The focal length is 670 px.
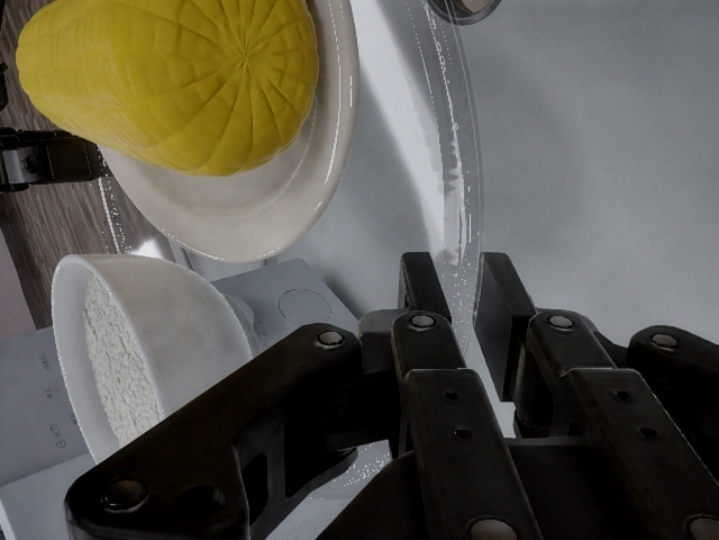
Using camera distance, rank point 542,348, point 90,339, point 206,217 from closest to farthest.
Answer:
point 542,348
point 206,217
point 90,339

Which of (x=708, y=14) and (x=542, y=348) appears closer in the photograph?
(x=542, y=348)

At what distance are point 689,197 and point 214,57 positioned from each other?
8.95 inches

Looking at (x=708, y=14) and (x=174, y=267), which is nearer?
(x=174, y=267)

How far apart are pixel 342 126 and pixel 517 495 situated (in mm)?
103

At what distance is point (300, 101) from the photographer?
15.4 centimetres

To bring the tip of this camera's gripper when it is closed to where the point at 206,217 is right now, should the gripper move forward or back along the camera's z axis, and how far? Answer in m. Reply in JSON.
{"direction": "forward", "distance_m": 0.056}

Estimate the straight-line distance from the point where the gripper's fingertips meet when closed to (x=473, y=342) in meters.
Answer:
0.24

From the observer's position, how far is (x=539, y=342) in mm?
124

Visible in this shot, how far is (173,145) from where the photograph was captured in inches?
5.81

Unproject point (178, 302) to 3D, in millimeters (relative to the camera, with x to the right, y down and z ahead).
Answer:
(-58, 10, 214)

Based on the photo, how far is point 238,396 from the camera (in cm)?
10.5

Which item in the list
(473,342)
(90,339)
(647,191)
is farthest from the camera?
(473,342)

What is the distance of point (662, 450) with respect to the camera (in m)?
0.09

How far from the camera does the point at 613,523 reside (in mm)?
85

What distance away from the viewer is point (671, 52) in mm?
279

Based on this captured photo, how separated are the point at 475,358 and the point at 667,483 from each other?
332 millimetres

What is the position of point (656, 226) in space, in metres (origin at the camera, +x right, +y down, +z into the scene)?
(0.135, -0.020, 0.302)

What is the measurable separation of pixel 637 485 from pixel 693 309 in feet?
0.80

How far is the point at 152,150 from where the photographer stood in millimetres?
154

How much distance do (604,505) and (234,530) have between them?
4.8 cm

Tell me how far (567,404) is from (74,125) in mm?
168

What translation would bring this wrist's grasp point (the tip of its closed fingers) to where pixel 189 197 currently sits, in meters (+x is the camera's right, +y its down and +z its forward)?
(-0.087, -0.031, 0.073)

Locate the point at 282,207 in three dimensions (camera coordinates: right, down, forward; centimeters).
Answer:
(-2.2, -1.8, 18.9)

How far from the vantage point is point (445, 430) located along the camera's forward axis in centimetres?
9.2

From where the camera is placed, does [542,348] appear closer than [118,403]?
Yes

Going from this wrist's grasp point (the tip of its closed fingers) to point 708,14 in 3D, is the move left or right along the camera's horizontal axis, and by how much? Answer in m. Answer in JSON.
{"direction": "right", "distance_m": 0.115}
